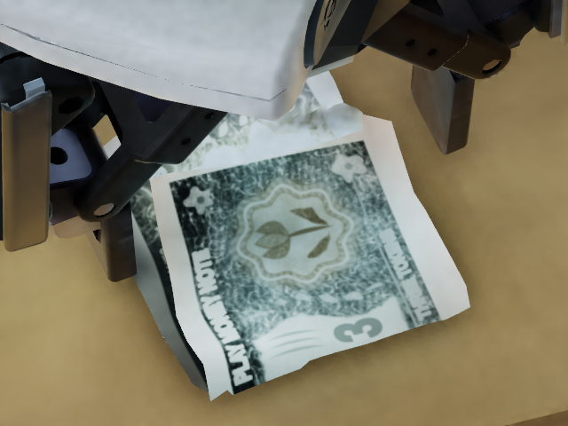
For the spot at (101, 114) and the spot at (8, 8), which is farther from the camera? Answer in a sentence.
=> Comparing how far the spot at (101, 114) and the spot at (8, 8) are from the camera, the farther is the spot at (101, 114).
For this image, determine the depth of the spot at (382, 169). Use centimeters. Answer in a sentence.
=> In this image, the depth of the spot at (382, 169) is roughly 55.8 cm.
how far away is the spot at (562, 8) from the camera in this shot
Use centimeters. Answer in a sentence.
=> From where the picture was taken, the spot at (562, 8) is about 50.8 cm away.
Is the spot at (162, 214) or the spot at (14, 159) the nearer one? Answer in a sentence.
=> Of the two, the spot at (162, 214) and the spot at (14, 159), the one nearest the camera is the spot at (14, 159).
